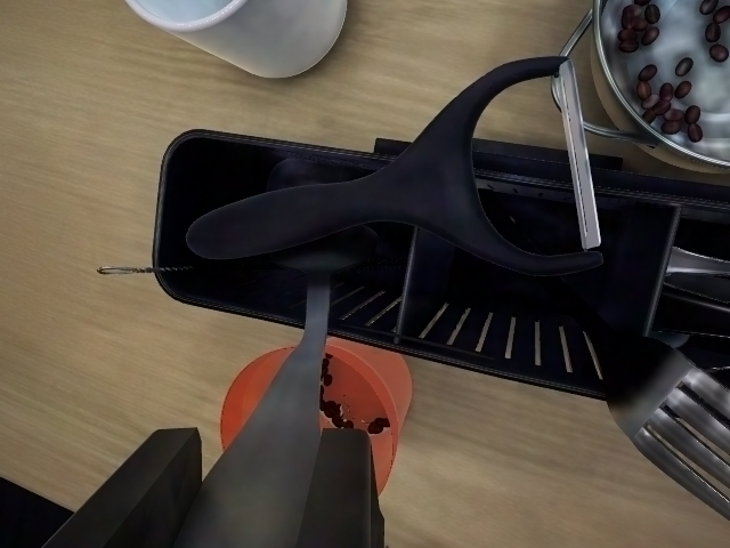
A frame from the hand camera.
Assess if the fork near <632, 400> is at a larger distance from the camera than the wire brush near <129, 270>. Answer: No.
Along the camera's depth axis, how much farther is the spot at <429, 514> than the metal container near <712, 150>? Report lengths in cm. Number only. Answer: 5.2
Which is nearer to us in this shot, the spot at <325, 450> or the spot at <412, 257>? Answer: spot at <325, 450>
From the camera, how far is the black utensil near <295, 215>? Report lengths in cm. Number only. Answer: 17.3
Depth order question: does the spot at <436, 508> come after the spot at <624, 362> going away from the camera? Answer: Yes.
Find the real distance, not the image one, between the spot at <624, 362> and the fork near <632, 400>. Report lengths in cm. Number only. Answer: 1.2
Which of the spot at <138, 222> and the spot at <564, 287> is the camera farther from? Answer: spot at <138, 222>
